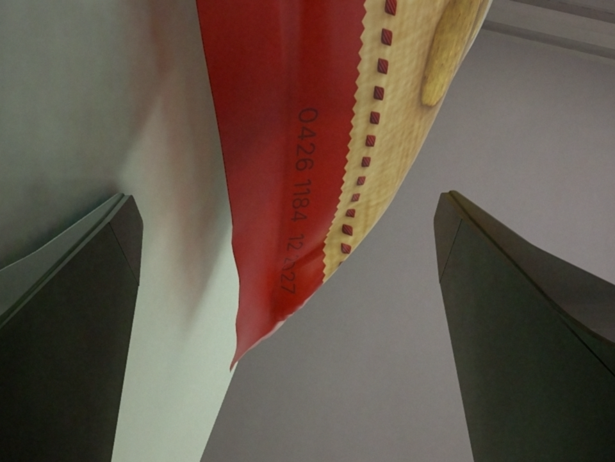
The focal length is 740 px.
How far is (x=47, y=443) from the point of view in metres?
0.099

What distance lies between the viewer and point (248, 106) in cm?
14.1

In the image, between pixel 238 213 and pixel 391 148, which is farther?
pixel 391 148

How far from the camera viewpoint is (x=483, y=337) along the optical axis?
0.115m

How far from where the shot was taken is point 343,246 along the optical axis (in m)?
0.203

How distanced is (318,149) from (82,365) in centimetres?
7.4

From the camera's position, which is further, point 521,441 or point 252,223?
point 252,223

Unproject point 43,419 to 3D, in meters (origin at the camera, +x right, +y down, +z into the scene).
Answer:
(-0.035, 0.025, 0.097)

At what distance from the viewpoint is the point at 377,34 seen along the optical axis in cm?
14.6

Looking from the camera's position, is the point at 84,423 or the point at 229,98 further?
the point at 229,98

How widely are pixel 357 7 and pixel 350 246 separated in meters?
0.080

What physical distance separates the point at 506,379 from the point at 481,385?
14mm

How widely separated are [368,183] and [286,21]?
6.1cm

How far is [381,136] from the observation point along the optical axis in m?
0.173

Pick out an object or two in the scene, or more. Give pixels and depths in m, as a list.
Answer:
- red chips bag [348, 99]: 0.156 m

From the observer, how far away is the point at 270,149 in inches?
6.13

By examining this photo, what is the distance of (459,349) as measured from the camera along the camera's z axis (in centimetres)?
13.2

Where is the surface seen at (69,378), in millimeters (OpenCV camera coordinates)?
(-34, 21, 107)
